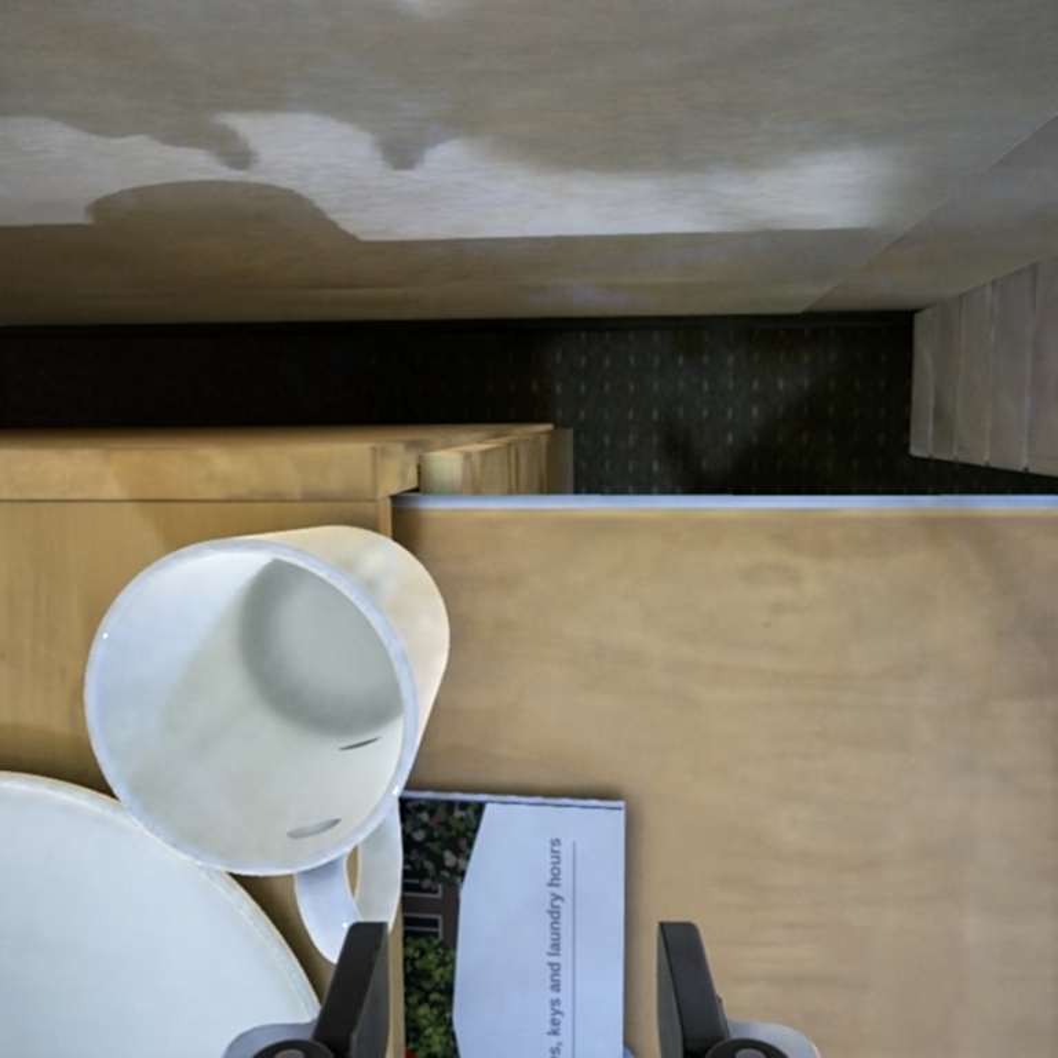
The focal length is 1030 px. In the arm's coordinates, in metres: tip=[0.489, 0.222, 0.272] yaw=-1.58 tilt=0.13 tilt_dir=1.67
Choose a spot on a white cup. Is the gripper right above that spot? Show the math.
White cup: at (274, 653)
Going straight down, the gripper lands at: (599, 662)
Error right in the image ≈ -0.114 m
Error up in the image ≈ 0.011 m
Image right, in the arm's axes = (cos(yaw), sin(yaw)) = (cos(-1.58), sin(-1.58)) = (-0.009, -1.000)
Image up, in the arm's axes = (-sin(yaw), cos(yaw)) = (1.000, -0.009)
Move = error right · image right + error up · image up = -0.114 · (-0.009, -1.000) + 0.011 · (1.000, -0.009) = (0.012, 0.114) m
New position = tip + move = (0.489, 0.222) + (0.012, 0.114) = (0.501, 0.336) m
Distance to move = √(0.012² + 0.114²) = 0.115 m
Lined up (within 0.02 m)? 0.115 ≥ 0.02, so no
